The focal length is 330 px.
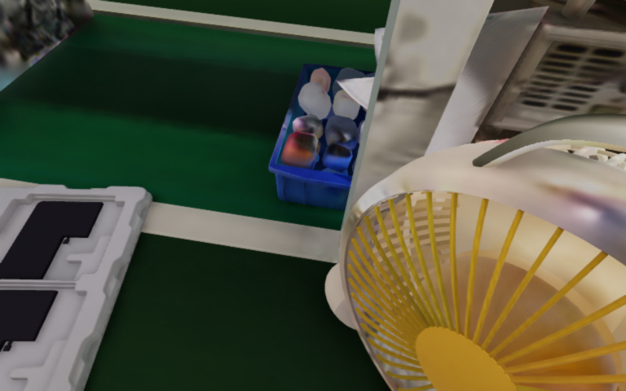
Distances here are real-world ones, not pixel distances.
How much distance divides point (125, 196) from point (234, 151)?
0.449 ft

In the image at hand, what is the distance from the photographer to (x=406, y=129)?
19.1 centimetres

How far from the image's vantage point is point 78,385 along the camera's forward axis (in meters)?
0.256

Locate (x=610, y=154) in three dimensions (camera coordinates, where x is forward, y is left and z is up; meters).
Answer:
(0.149, -0.134, 0.019)

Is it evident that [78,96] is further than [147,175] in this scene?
Yes

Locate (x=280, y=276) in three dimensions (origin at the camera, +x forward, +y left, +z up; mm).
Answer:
(325, 32, -80)

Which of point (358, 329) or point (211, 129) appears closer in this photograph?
point (358, 329)

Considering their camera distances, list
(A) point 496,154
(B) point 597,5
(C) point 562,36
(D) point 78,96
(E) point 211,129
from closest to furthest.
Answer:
(A) point 496,154 → (C) point 562,36 → (B) point 597,5 → (E) point 211,129 → (D) point 78,96

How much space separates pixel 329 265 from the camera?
1.097 feet

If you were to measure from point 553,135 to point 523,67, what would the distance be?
0.562 ft

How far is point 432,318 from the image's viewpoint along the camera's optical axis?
0.171m

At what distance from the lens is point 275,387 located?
0.877ft

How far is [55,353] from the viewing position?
0.266m

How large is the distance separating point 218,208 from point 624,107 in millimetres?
382

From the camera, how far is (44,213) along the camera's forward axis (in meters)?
0.346

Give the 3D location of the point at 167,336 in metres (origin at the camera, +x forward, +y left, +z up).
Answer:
(0.287, 0.126, -0.122)

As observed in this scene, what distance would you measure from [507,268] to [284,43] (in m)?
0.566

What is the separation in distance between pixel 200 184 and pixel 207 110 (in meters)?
0.139

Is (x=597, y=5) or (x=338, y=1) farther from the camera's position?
(x=338, y=1)

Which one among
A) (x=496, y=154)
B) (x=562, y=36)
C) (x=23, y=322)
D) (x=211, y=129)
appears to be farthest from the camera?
(x=211, y=129)

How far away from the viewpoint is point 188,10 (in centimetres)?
65.2

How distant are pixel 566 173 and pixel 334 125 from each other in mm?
251

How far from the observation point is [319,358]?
282mm
